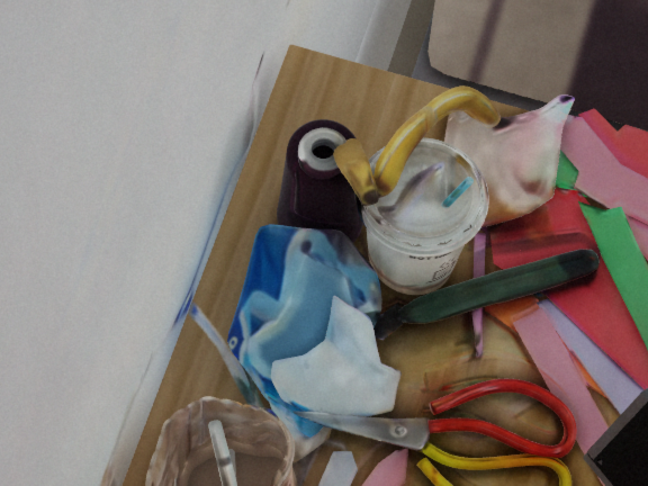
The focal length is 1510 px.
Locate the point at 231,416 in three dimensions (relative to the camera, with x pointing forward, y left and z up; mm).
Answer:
(995, 61, -115)

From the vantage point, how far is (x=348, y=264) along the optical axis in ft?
3.527

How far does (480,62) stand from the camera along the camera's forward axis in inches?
58.25

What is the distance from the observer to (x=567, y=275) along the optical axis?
1.098 meters

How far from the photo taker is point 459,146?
1.145 meters

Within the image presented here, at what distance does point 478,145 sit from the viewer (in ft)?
3.751

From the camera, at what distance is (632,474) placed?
857mm

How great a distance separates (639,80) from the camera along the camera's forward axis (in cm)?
146.6

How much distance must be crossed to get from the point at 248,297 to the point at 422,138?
0.164 metres

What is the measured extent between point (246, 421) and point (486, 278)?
0.215m

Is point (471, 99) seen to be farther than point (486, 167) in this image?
No

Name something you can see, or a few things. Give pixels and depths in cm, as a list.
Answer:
- pale strip [333,474]: 104.7 cm
- white tissue [356,368]: 106.0 cm

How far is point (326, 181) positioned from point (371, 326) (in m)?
0.113

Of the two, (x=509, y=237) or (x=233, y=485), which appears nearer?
(x=233, y=485)

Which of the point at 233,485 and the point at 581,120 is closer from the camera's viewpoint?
the point at 233,485

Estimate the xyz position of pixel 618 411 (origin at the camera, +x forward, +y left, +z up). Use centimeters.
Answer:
(107.1, -20.9, -11.9)

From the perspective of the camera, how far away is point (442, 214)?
101.5 cm

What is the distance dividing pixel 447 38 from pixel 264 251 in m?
0.502
